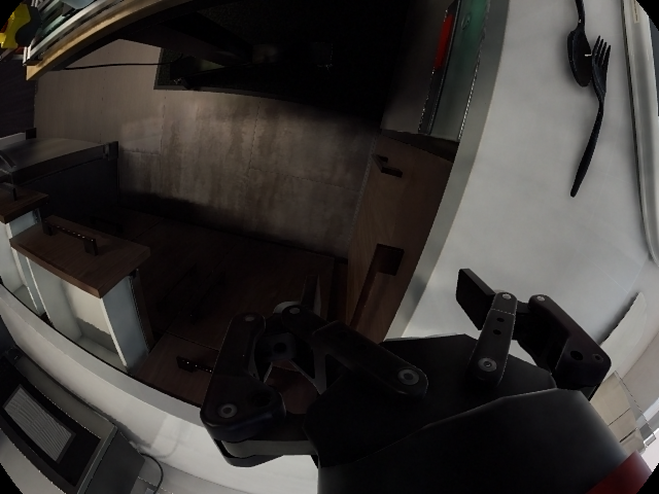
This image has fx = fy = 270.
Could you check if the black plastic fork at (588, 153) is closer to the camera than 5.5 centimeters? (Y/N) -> N
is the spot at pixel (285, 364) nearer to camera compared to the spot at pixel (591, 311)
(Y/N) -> N
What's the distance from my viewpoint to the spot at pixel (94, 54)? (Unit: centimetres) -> Maybe 77.3 centimeters.
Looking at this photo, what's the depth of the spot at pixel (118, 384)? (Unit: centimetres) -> I'd estimate 38.2 centimeters.
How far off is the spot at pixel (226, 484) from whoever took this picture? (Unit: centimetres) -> Roughly 61.1 centimeters from the viewpoint.
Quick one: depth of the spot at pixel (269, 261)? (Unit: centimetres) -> The depth is 94.5 centimeters.
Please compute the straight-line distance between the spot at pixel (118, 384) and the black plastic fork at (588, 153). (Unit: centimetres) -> roughly 76.3 centimeters
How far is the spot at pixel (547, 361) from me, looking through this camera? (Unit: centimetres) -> The camera is 8.6 centimeters from the spot at pixel (547, 361).
